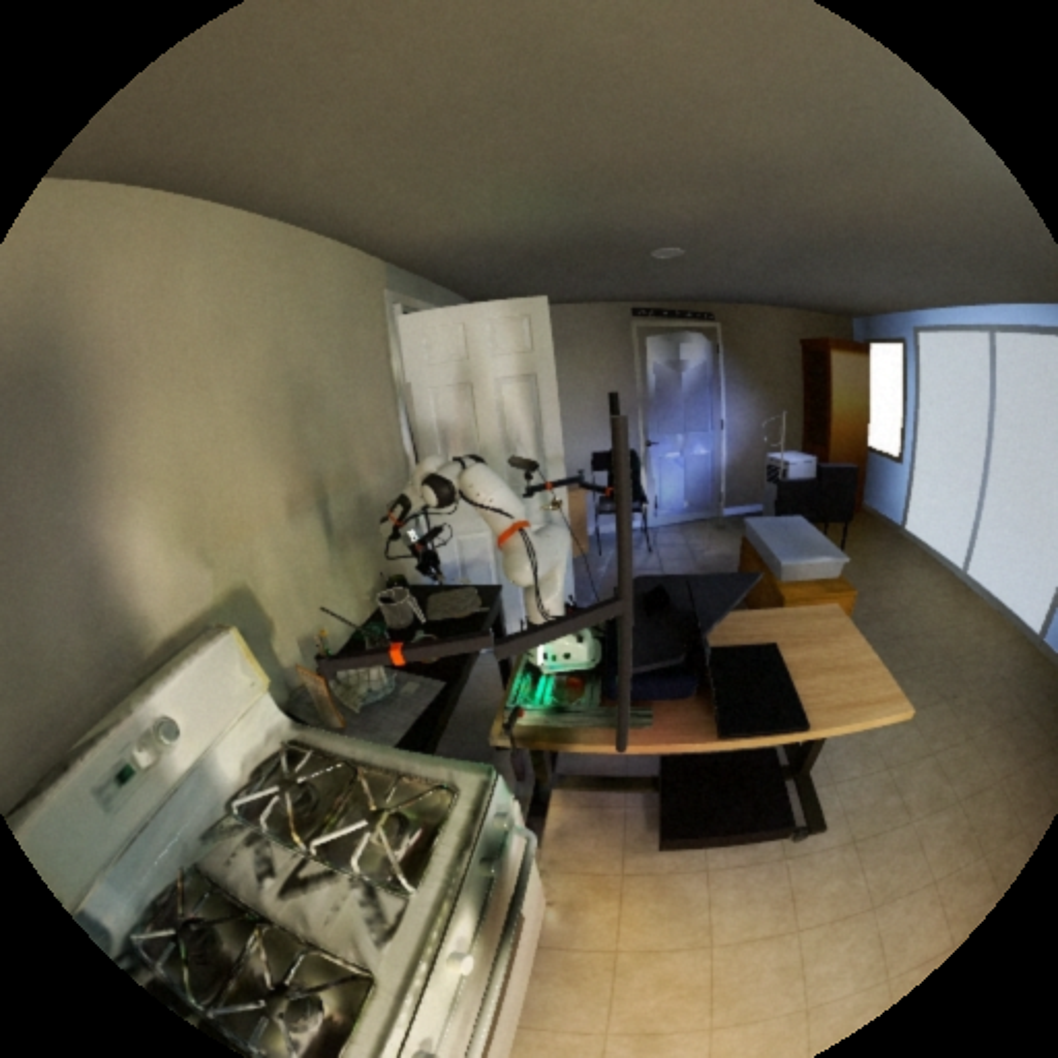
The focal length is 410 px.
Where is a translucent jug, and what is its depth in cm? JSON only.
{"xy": [403, 604], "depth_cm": 144.7}
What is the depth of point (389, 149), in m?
0.733
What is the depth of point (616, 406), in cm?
111.9
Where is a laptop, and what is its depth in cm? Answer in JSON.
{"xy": [749, 685], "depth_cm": 97.8}
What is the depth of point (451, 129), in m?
0.693
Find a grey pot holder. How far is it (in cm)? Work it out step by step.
Pixel: (447, 602)
Edge pixels: (428, 608), (479, 598)
Span in pixels = sqrt((479 - 428)**2 + (608 - 598)**2) = 52 px
True span ~ 20.9 cm
Distance = focal length * true span / span in pixels = 410 * 20.9 / 52 = 164.8 cm
